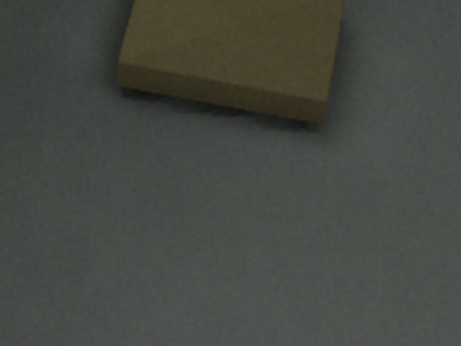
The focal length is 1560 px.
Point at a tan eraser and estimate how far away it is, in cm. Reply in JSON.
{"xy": [240, 12], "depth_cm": 57.3}
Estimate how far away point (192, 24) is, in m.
0.567
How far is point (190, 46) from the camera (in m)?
0.561
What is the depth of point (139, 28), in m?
0.561
